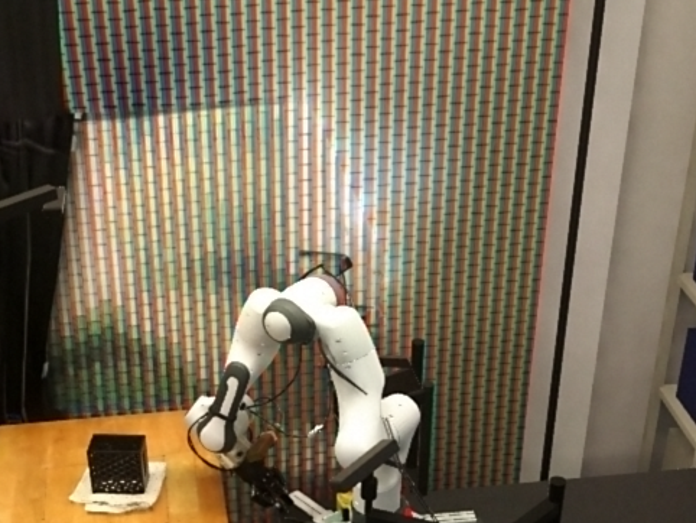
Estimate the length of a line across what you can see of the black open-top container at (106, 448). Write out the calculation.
Physical size ≈ 15.0 cm
Edge pixels: (88, 464), (148, 464)
Size in the image = 148 - 88 = 60 px
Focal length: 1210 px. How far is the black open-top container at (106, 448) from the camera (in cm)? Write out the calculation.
Depth = focal length · physical size / size in the image = 1210 · 15.0 / 60 = 302.5 cm
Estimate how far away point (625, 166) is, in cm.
369.6
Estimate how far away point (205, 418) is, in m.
2.84
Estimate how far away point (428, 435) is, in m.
3.04
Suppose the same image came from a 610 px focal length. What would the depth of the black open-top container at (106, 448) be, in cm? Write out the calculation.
Depth = focal length · physical size / size in the image = 610 · 15.0 / 60 = 152.5 cm
